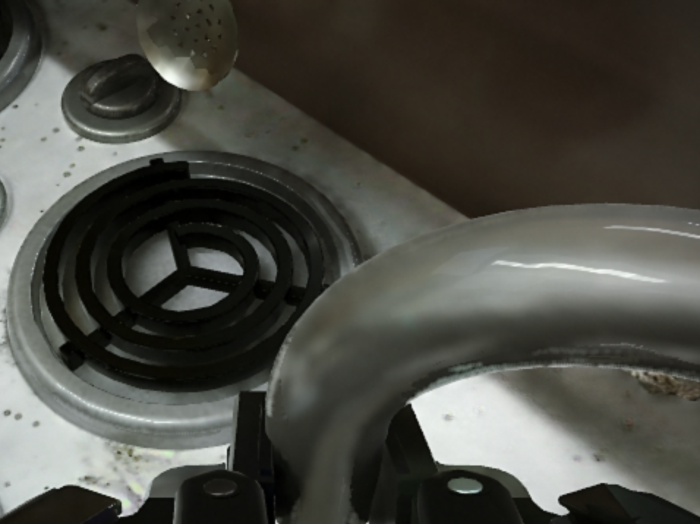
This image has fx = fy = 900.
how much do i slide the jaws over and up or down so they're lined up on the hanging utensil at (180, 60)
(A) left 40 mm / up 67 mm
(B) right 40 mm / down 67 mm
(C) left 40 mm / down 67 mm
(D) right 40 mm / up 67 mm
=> (A) left 40 mm / up 67 mm
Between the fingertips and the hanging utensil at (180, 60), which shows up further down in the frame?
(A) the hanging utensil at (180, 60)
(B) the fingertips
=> (B) the fingertips
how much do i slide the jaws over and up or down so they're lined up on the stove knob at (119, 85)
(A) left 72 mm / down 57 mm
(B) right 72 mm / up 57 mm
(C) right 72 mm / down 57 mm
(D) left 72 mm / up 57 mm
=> (D) left 72 mm / up 57 mm
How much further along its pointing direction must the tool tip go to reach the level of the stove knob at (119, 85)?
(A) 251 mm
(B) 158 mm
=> (A) 251 mm
